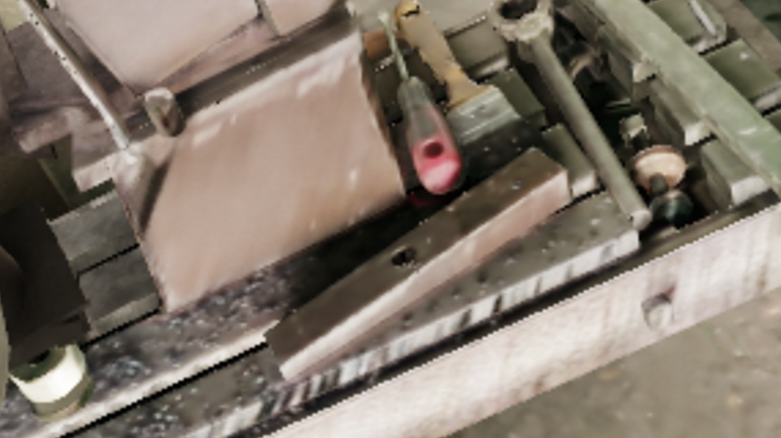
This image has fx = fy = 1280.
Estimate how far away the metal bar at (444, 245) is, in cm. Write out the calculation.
Physical size ~ 18.1 cm
Endpoints: (275, 358), (563, 167)
Size in the image = sqrt((563 - 275)**2 + (358 - 167)**2) = 346 px
Distance = focal length * physical size / size in the image = 1280 * 18.1 / 346 = 67.0 cm
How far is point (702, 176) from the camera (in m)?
0.71
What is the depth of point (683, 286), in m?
0.67
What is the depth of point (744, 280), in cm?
67.9
